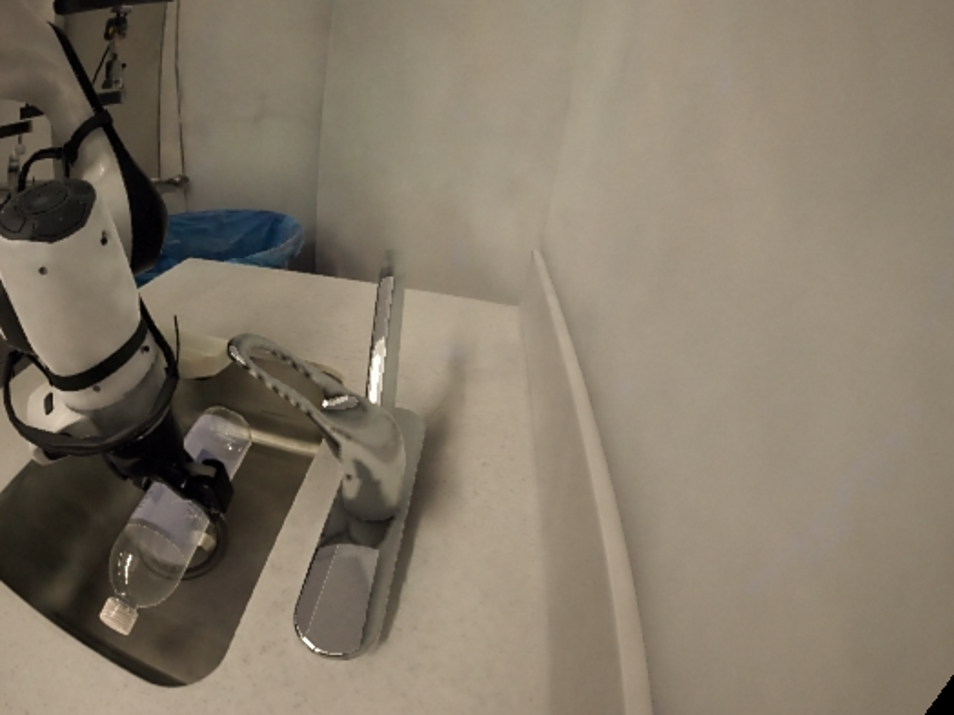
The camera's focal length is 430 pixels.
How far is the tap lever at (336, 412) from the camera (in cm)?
28.0
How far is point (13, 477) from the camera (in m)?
0.253
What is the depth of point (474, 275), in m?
0.793
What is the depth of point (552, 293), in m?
0.503
